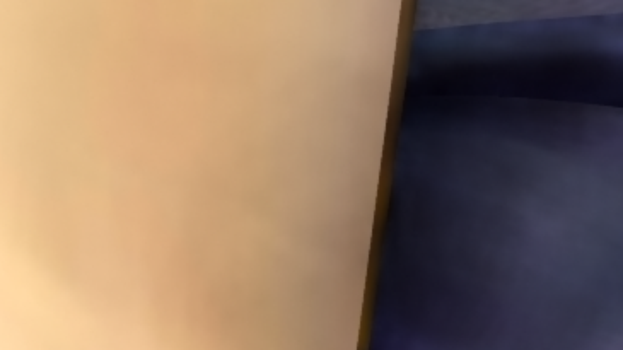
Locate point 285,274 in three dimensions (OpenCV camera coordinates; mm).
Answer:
(-4, 14, 80)

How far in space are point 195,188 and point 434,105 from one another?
24.8cm

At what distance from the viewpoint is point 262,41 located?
0.07 meters

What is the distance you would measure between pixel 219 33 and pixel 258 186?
0.067 feet

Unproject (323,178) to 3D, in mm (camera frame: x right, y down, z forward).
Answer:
(1, 1, 72)

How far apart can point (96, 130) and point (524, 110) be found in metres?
0.24

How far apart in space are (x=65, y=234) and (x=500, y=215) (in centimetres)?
22.0

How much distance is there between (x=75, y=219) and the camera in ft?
0.34

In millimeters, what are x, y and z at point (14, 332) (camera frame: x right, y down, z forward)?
(-74, 39, 131)

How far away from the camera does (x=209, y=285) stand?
89 mm

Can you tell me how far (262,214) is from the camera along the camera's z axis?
0.08 m

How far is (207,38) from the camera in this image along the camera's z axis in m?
0.07

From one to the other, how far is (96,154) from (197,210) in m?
0.02

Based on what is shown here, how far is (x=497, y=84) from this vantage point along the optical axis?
1.113ft

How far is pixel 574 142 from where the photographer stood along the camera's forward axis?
0.27 m

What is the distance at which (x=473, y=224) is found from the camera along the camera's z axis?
29.2cm

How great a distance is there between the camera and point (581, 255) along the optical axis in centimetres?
26.3
